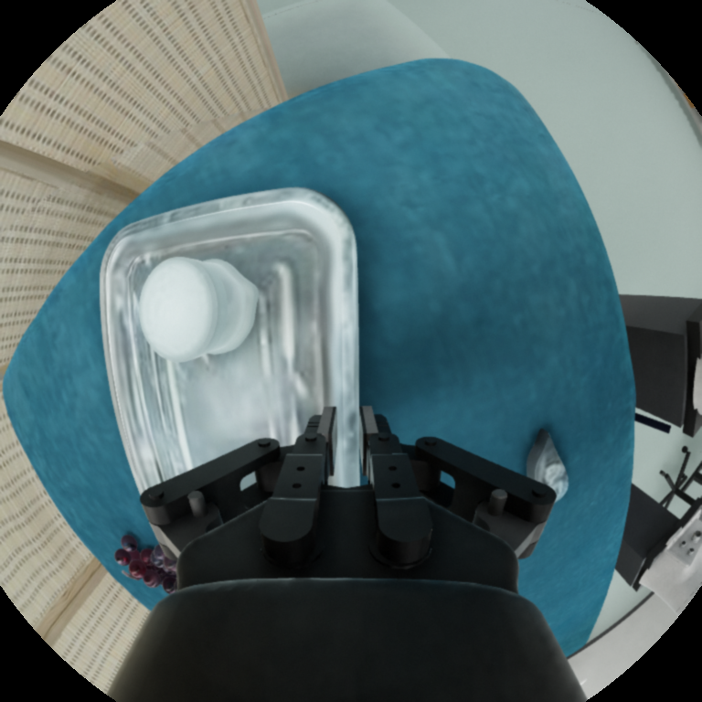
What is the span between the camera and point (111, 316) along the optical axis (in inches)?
6.30

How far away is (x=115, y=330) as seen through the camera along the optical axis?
163 millimetres

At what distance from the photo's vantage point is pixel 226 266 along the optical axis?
0.499 feet

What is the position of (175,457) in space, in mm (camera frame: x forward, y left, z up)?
(189, 138, -84)

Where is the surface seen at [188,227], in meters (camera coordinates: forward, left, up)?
(0.147, 0.099, 0.076)

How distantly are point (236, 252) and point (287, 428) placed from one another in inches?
4.45

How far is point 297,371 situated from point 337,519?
11.0 cm

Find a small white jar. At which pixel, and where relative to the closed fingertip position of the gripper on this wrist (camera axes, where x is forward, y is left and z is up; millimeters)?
(239, 330), offset (3, 61, 52)

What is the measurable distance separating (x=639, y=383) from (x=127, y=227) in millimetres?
623

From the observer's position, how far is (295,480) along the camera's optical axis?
0.250 feet

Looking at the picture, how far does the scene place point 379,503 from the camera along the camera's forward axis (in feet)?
0.21

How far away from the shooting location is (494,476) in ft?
0.26

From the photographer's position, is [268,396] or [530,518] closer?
[530,518]

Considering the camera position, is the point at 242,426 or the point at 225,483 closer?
the point at 225,483

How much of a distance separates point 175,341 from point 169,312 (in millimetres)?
15

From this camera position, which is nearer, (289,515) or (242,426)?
(289,515)

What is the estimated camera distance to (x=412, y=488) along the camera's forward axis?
7.2 cm

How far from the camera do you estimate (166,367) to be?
17.6 centimetres
